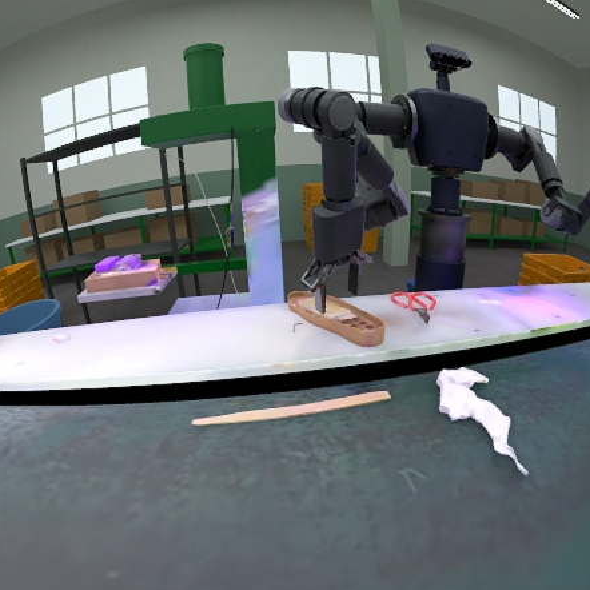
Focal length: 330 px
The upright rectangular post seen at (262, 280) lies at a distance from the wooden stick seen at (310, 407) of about 44.5 centimeters.
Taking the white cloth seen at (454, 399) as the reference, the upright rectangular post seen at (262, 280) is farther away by 40.8 centimeters.
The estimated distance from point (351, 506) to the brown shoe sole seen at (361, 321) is 35.5 centimeters.
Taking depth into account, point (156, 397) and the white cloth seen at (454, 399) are 49.2 centimeters apart.
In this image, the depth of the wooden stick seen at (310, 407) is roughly 47.4 centimeters.
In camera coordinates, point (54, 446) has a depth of 37.7 centimeters.
